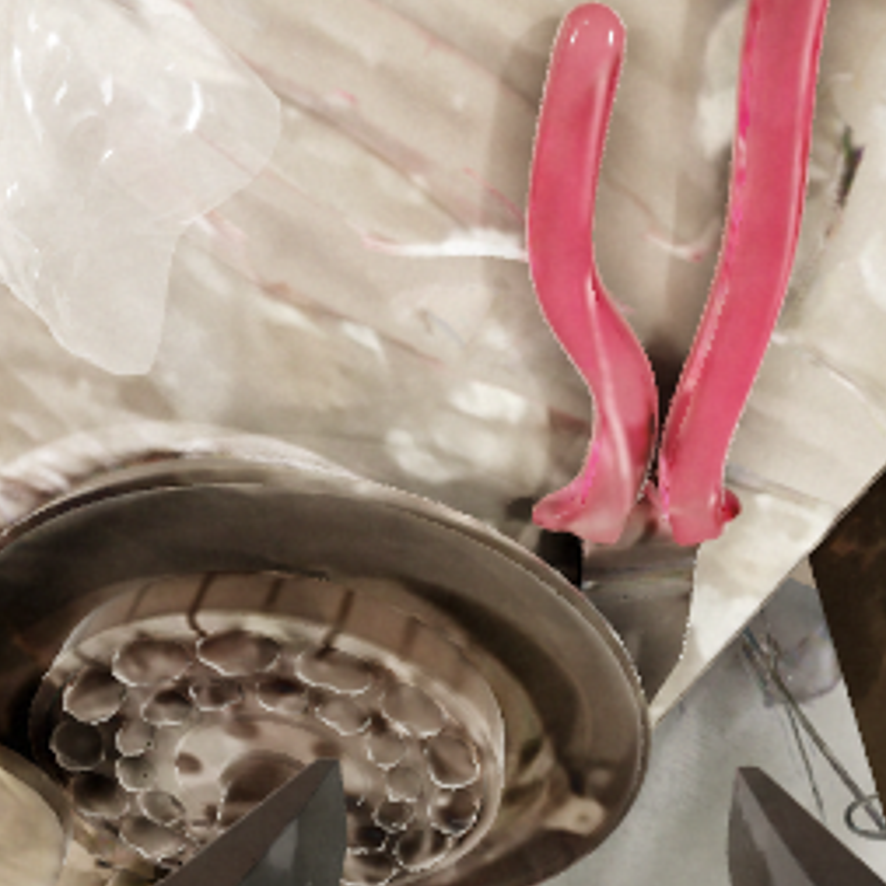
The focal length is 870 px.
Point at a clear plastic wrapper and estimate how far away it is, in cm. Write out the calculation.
Location: (148, 159)
Edge pixels: (14, 293), (168, 14)
Span in pixels = √((168 - 14)² + (293 - 14)²) = 319 px
Physical span ≈ 6.5 cm
Depth = focal length × physical span / span in pixels = 870 × 6.5 / 319 = 17.7 cm
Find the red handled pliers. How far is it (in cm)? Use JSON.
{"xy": [733, 334], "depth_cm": 18.6}
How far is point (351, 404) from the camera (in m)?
0.22
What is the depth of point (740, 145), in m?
0.17
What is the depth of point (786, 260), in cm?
17.7
